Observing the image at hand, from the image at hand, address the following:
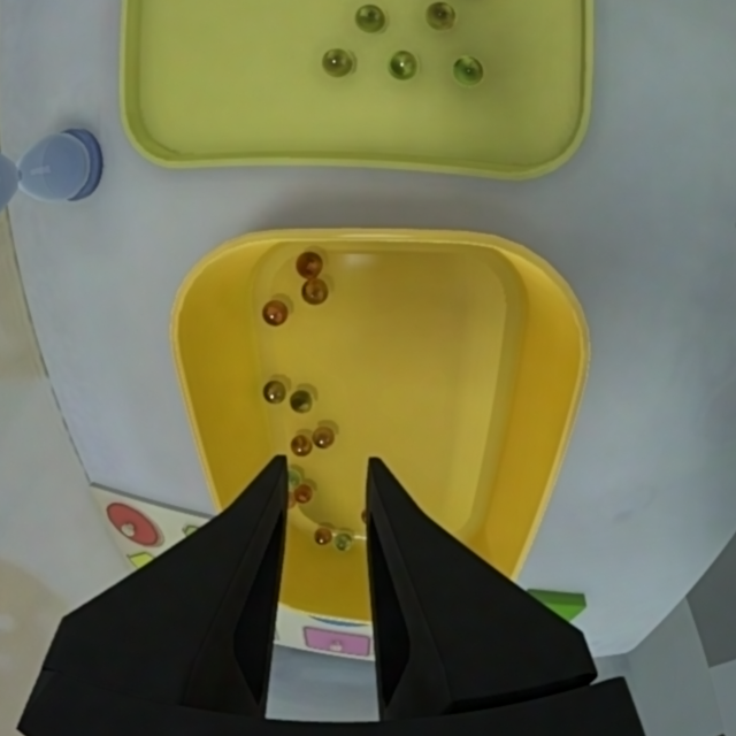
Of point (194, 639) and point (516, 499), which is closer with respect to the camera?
point (194, 639)

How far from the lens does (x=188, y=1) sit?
13.4 centimetres

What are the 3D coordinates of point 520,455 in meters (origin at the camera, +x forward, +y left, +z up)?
(0.199, -0.074, -0.043)

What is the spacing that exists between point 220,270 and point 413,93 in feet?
0.353

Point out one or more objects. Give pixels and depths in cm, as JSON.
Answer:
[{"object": "wooden shape puzzle board", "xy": [170, 524], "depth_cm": 31.2}]

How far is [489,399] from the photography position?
0.218 metres

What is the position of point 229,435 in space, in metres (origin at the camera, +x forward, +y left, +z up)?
(0.202, 0.067, -0.034)

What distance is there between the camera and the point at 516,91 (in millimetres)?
145

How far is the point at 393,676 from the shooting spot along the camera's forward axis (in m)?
0.079

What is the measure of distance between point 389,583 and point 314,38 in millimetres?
197

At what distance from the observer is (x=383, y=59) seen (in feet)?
0.476

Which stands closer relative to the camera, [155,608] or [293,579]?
[155,608]

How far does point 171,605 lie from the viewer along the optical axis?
4.6 cm

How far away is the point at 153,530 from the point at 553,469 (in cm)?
31.6

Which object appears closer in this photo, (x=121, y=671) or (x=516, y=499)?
(x=121, y=671)

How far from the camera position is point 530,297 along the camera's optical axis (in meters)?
0.177

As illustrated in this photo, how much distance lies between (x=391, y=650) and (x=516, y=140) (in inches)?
7.17

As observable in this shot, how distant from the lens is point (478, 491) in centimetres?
25.0
